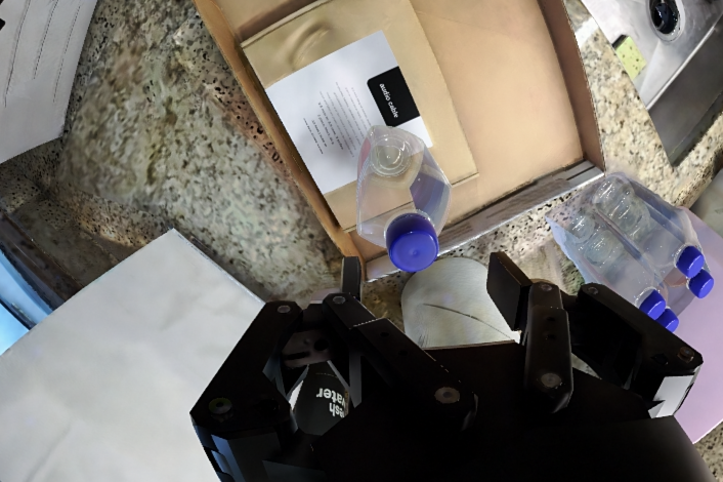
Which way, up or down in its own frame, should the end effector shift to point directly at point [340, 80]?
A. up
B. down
A
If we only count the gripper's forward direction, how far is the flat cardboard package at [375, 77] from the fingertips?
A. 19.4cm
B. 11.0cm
A
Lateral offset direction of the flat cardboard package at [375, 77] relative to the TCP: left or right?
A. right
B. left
B
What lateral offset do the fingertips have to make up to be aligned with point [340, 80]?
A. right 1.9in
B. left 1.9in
B
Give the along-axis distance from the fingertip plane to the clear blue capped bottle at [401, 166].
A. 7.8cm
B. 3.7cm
A
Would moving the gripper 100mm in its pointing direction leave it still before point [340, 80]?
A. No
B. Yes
B
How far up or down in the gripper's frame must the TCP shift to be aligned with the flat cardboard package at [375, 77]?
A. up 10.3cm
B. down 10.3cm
A
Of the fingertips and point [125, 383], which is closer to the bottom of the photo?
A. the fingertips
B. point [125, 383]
B
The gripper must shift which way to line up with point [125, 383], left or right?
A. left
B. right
A
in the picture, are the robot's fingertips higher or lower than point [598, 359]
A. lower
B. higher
B
